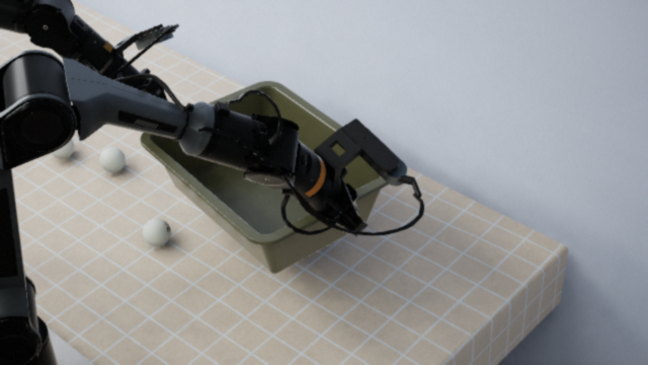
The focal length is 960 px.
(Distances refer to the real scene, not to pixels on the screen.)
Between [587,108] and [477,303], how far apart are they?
296mm

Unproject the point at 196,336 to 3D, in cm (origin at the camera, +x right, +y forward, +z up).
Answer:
(-16.5, 124.9, -20.0)

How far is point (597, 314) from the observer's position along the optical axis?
140.9 centimetres

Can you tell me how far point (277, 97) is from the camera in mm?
1429

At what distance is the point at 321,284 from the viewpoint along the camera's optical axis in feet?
4.340

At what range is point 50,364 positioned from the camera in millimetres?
1102

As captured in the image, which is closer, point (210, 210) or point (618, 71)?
point (618, 71)

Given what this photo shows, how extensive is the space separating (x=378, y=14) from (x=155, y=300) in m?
0.522

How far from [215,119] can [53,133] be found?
0.165 metres

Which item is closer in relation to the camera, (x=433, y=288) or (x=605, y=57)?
(x=605, y=57)

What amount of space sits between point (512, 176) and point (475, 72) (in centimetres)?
16.5

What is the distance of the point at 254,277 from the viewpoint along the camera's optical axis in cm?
133.3

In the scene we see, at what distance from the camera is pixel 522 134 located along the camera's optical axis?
1337 millimetres

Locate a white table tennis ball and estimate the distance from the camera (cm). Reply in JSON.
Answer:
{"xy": [155, 237], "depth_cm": 135.7}

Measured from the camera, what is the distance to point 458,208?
4.755ft

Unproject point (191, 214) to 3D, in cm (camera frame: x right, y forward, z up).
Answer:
(-19.8, 143.7, -4.8)

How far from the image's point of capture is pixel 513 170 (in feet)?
4.533
